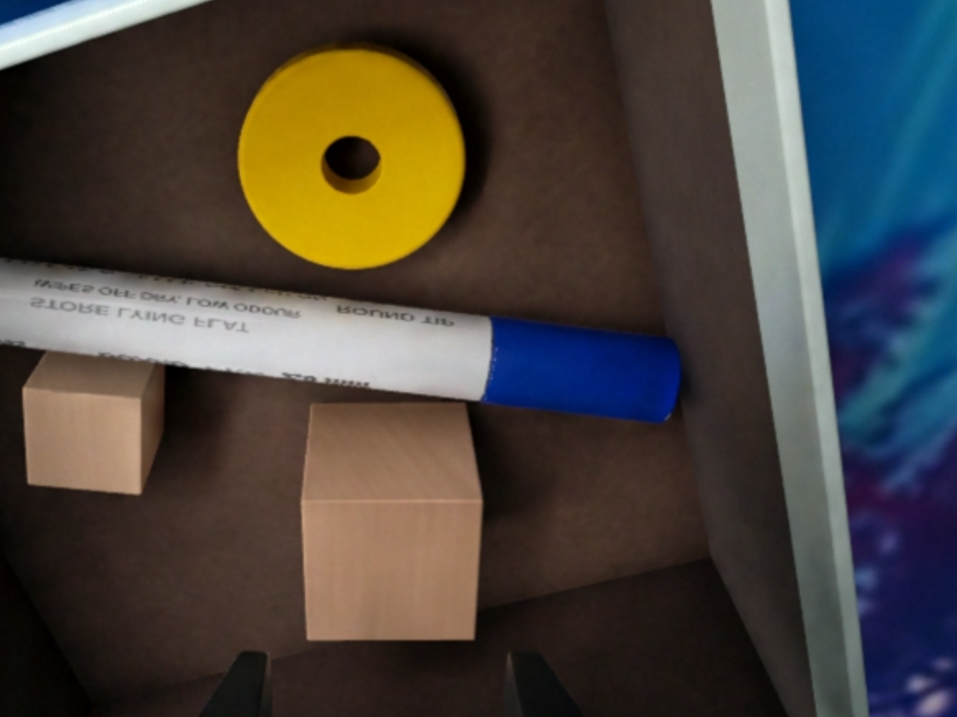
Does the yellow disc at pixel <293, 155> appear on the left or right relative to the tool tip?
left
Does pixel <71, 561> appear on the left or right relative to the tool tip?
left
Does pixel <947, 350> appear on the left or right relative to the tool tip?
right
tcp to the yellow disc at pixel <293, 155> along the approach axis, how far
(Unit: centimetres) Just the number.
5
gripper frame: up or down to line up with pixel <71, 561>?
down
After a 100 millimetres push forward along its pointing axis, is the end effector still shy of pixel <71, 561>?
nope
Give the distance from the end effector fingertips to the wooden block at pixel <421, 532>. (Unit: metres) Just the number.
0.03
